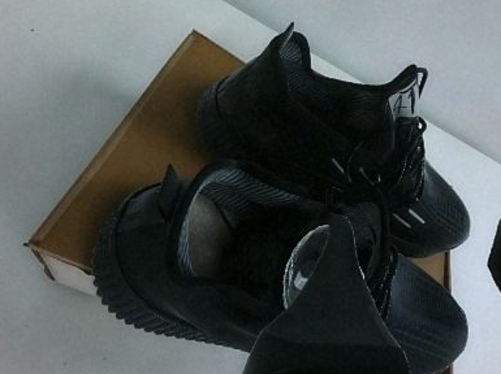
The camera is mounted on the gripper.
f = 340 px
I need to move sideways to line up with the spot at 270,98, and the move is 60 mm left.
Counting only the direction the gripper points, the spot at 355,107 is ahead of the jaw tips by 183 mm.
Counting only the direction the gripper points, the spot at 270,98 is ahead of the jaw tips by 107 mm.
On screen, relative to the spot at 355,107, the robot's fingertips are lower.
